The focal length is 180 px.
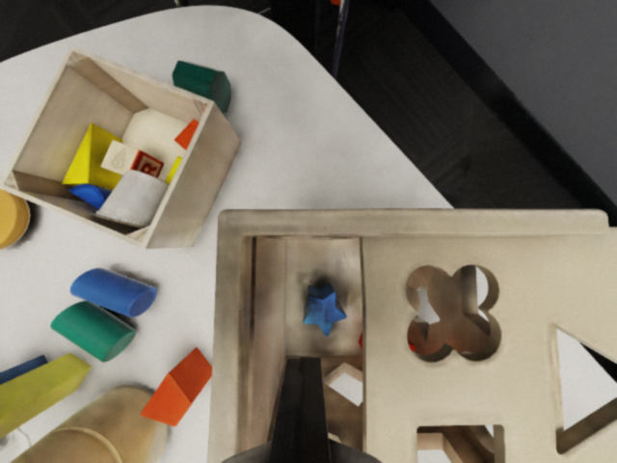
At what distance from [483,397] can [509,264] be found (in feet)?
0.175

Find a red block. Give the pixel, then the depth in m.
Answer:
[194,380], 0.172 m

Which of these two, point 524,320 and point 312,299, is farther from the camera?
point 312,299

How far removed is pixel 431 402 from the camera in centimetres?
7.2

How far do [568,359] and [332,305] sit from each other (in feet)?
0.900

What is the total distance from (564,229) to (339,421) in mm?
154

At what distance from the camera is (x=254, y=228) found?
6.4 cm

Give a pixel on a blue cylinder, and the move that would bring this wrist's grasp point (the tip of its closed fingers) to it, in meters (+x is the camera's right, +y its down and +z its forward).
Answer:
(116,289), offset (-0.183, 0.003, 0.115)

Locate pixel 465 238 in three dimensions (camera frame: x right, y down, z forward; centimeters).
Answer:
(6.5, 0.3, 7.6)

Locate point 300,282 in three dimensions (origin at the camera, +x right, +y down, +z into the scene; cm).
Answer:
(-0.9, 5.4, 19.7)

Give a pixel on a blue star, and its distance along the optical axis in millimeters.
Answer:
(322, 308), 157 millimeters

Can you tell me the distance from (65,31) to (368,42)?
1597 millimetres

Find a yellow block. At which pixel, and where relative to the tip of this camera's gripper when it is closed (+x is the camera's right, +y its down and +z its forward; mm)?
(45,378), offset (-241, 83, 108)

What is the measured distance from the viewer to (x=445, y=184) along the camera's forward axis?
3.021ft

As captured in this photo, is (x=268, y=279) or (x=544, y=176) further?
(x=544, y=176)

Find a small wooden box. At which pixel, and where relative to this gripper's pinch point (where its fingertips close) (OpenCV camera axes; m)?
(34, 166), offset (-0.234, -0.108, 0.096)

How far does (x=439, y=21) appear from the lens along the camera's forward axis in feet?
2.917

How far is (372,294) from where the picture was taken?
7.4 cm

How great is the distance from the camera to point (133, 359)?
0.652ft

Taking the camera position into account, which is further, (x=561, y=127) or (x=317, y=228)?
(x=561, y=127)

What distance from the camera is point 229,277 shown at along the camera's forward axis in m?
0.063

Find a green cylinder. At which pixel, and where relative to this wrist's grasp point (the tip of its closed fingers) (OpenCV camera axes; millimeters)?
(83, 326), offset (-211, 37, 112)

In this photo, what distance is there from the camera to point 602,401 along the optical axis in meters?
0.197
